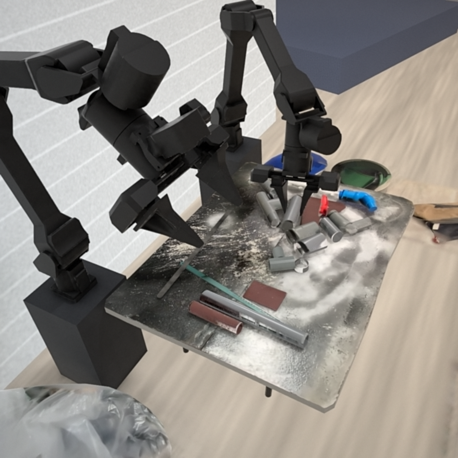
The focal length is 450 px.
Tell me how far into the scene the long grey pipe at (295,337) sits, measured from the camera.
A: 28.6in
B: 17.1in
A: 28.6in
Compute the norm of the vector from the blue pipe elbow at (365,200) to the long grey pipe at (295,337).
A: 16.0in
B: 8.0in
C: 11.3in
A: 16.0in
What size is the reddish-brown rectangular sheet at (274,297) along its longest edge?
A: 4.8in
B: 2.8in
B: 2.8in
